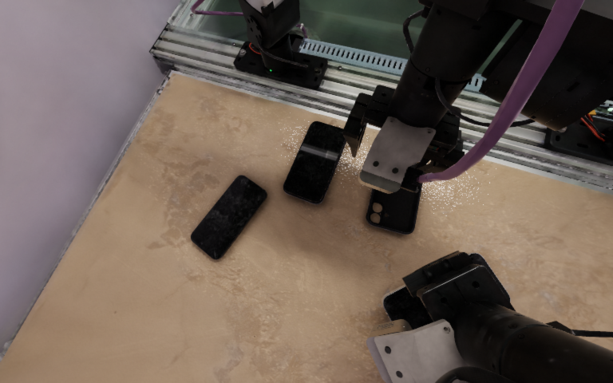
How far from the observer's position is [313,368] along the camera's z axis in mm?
310

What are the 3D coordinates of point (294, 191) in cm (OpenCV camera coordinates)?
(-2.1, -0.1, 36.1)

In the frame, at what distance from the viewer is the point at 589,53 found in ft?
0.377

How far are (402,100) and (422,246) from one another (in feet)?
0.779

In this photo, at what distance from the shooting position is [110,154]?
497 mm

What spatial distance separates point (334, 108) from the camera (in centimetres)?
43.5

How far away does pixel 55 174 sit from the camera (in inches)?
16.37

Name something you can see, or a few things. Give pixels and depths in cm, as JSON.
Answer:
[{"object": "black phone", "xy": [225, 215], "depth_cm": 37.3}]

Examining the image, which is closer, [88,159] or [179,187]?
[179,187]

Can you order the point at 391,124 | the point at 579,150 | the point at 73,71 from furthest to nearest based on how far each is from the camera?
the point at 73,71
the point at 579,150
the point at 391,124

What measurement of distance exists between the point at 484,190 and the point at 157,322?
0.589m

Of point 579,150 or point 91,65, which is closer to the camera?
point 579,150

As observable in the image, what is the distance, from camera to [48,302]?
1.244 feet

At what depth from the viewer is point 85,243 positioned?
0.400 metres

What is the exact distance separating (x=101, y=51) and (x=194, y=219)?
0.399 metres

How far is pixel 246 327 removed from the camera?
1.093 ft

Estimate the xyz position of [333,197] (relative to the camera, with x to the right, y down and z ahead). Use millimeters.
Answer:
(48, 11, 371)

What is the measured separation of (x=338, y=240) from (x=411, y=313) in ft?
0.455
